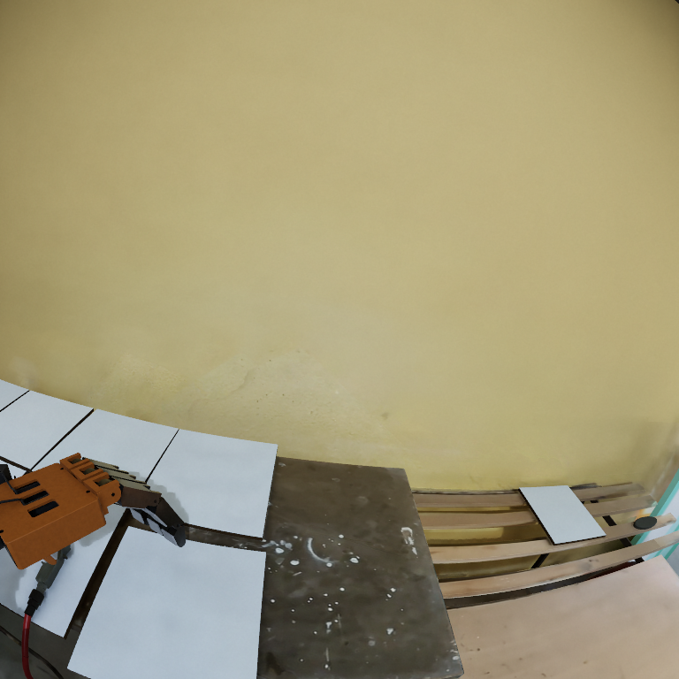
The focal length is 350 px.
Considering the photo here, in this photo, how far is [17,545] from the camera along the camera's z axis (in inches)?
7.25

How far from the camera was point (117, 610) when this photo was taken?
0.324 m

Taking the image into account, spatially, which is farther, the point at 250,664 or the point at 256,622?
the point at 256,622

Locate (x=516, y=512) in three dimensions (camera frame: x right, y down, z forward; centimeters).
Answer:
(61.2, 59.6, 100.4)

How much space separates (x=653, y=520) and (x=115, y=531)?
1.777m

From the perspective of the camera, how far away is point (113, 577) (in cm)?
37.4

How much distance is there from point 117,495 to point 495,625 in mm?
852

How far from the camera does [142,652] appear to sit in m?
0.278

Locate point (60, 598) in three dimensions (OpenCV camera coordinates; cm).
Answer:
(-41.2, 38.2, 29.8)

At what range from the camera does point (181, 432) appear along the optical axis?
785 mm

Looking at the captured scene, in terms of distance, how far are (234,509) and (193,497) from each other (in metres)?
0.088

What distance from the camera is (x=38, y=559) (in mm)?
202

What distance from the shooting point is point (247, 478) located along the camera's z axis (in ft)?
2.247

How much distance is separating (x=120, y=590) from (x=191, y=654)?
5.92 inches

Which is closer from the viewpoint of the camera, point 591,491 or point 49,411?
point 49,411

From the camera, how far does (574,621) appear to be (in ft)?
1.825

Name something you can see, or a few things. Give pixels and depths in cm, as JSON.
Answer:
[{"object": "white panel", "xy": [575, 517], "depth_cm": 95.3}, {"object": "grey air blow gun", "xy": [46, 579], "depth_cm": 30.0}]

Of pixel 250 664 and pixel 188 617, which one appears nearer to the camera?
pixel 250 664
